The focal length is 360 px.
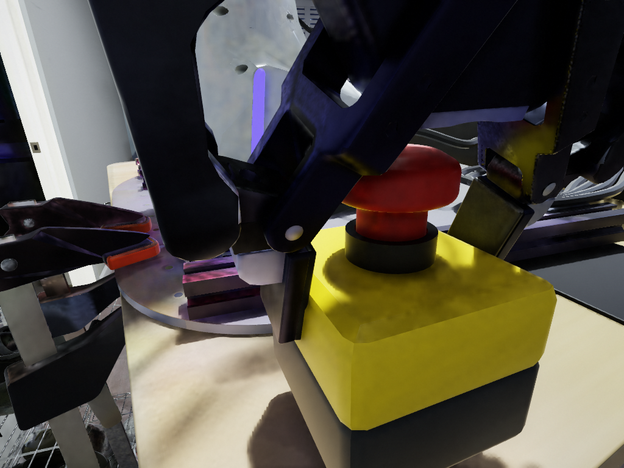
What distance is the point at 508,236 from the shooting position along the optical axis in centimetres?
11.6

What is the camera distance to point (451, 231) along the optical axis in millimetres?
138

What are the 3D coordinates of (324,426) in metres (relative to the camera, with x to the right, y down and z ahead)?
(0.004, 0.054, 0.101)

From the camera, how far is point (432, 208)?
9.5 cm

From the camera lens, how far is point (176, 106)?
0.050 meters

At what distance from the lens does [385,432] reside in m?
0.089

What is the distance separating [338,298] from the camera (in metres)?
0.093

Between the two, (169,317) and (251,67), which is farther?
(251,67)

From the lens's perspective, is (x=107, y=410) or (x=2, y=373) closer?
(x=107, y=410)

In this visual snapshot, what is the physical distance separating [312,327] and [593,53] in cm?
8.5

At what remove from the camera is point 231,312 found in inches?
8.05

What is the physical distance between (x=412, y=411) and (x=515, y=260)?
8.05 inches

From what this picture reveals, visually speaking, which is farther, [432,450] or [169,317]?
[169,317]

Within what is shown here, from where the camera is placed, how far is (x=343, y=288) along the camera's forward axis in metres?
0.098

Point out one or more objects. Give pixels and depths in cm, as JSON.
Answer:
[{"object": "wire shelf rack", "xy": [46, 449], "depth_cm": 66.8}, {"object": "black clamp", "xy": [41, 370], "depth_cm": 24.0}]

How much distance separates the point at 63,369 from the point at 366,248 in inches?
10.03

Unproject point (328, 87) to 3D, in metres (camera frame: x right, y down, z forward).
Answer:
(0.004, -0.034, 0.084)

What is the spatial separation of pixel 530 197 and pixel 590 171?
20mm
